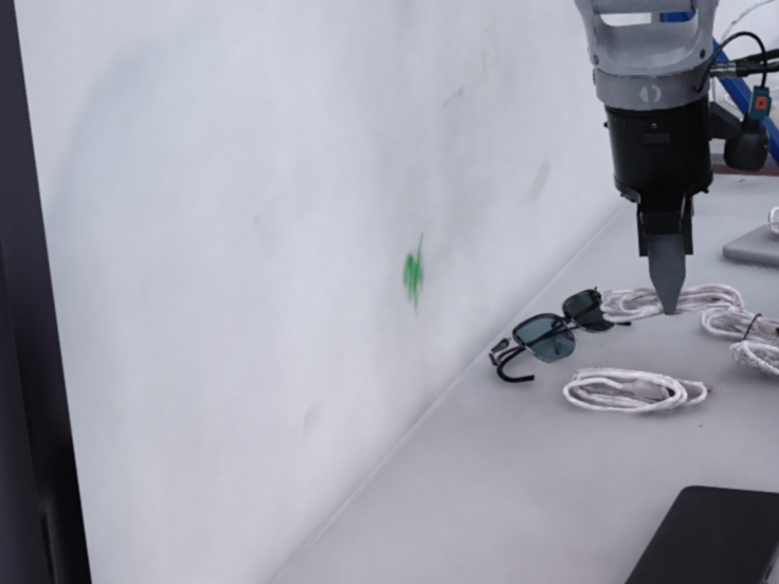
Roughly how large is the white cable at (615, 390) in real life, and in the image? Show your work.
True size ≈ 9.8 cm
Endpoints: (565, 386), (704, 398)
Apparent size = √((704 − 565)² + (398 − 386)²) = 140 px
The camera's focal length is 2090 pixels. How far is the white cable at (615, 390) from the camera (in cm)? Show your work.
Distance = focal length × true size ÷ apparent size = 2090 × 9.8 ÷ 140 = 146.3 cm
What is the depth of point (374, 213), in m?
1.341
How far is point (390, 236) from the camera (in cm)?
136.8
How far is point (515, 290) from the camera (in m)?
1.607
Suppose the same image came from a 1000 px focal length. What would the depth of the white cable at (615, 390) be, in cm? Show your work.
Distance = focal length × true size ÷ apparent size = 1000 × 9.8 ÷ 140 = 70.0 cm
